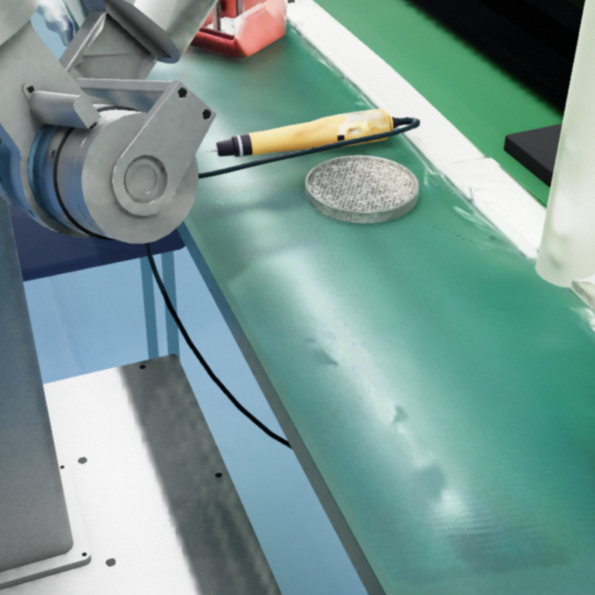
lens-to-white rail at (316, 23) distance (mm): 1444
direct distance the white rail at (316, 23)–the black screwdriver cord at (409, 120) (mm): 381
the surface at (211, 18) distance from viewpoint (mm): 1437
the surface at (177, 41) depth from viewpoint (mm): 580
